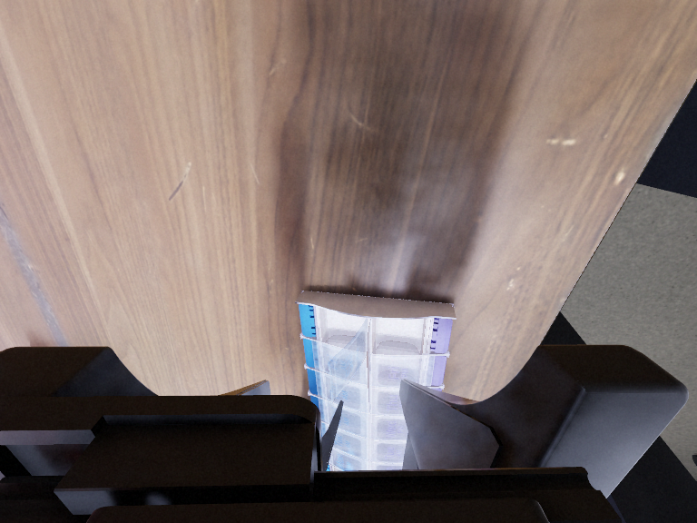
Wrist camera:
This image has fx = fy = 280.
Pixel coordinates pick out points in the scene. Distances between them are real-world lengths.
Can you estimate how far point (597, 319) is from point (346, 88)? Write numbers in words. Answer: One thousand three hundred sixty millimetres
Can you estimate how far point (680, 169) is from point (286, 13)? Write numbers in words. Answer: Five hundred seven millimetres
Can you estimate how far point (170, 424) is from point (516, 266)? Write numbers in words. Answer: One hundred ninety millimetres
